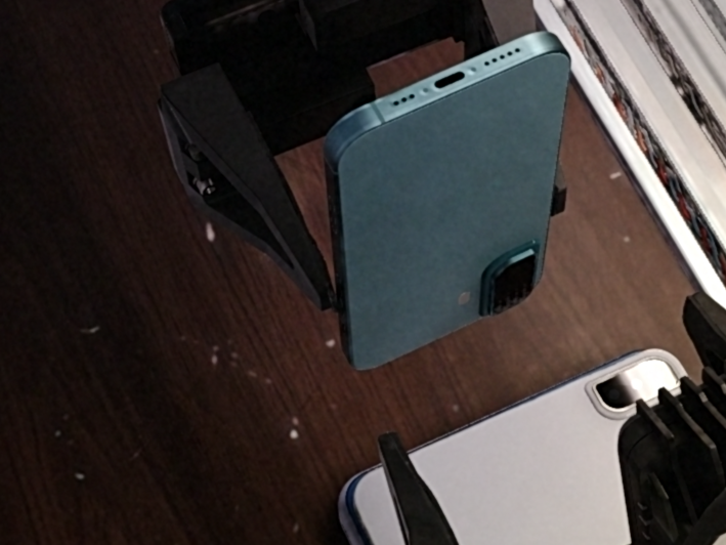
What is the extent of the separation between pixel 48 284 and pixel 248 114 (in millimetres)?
268

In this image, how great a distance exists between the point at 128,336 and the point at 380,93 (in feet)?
0.541

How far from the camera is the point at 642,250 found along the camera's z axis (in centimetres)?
76.4

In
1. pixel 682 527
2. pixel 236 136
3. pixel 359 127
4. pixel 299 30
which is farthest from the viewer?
pixel 299 30

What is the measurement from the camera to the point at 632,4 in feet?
2.717

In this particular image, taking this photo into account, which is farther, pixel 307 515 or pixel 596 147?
pixel 596 147

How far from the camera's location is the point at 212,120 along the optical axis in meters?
0.519

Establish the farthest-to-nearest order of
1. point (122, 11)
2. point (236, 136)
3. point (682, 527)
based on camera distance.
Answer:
point (122, 11) > point (236, 136) > point (682, 527)

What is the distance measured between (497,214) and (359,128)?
0.088 metres

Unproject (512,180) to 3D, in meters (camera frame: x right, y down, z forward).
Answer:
(0.043, -0.027, 0.501)

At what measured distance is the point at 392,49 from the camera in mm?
573

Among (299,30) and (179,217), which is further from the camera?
(179,217)

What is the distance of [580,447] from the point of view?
2.260 ft

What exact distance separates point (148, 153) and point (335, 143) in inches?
14.18

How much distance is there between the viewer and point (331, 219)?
0.481 metres

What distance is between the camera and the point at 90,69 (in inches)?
32.01

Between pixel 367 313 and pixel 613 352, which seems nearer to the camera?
pixel 367 313

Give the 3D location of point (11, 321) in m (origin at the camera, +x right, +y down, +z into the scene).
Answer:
(-0.153, 0.021, 0.754)

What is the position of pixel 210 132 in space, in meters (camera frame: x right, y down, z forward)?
(-0.046, -0.042, 0.518)

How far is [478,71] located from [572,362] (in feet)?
1.027

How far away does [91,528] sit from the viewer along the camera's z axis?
0.710 metres

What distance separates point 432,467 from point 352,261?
20.9 cm

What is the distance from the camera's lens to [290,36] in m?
0.569
